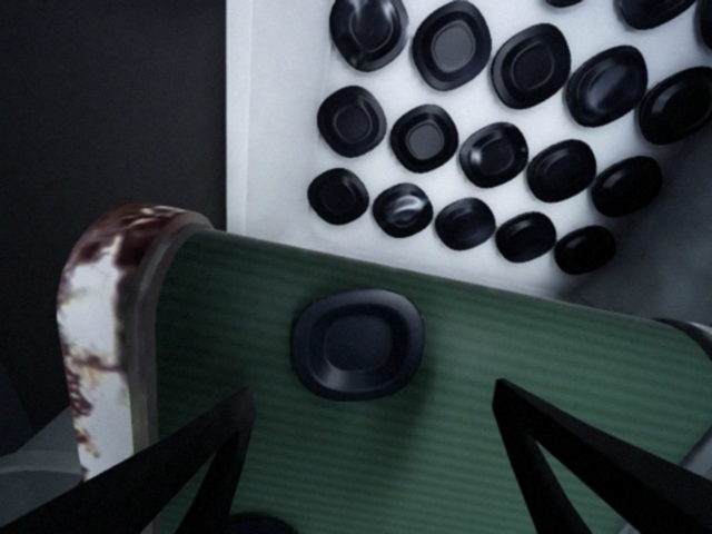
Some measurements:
**How far does the black disc located at (462, 31) lie from the point of view of this shot? In centimetres, please.**
That's 24.5 centimetres.

**The point at (695, 31): how much farther than the rounded disc located at (379, 325)? In centimetres, please.**
By about 11.3 centimetres.

**closer to camera: the point at (284, 165) or the point at (498, 267)?**
The point at (284, 165) is in front.

**I'm trying to figure out if the point at (615, 288) or the point at (525, 445) is closer to the camera. Which?**
The point at (525, 445), I think.

**Can you tell me whether the point at (369, 385) or the point at (394, 160) is closer to the camera?**
It's the point at (369, 385).

**Let me check the distance from the point at (369, 385) to the black disc located at (462, 31). In centimetres, please.**
Straight line: 28.8 centimetres.

**Please determine how far apart the point at (394, 160) and the rounded disc located at (379, 325) are. In centimetres, please.**
That's roughly 22.5 centimetres.

